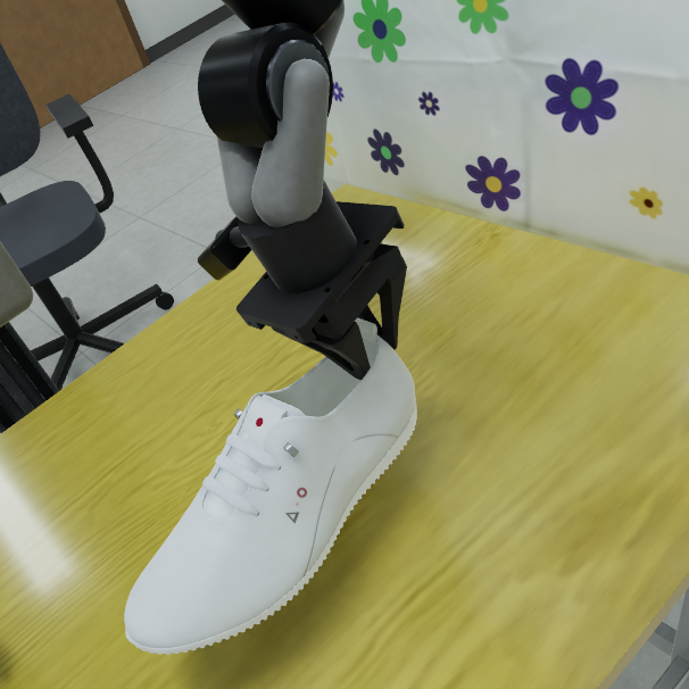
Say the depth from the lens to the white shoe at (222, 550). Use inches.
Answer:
15.6 in.
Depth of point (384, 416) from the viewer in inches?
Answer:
18.6 in.
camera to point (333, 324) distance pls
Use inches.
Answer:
15.9 in.
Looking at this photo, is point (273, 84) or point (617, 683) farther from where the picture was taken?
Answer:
Point (617, 683).
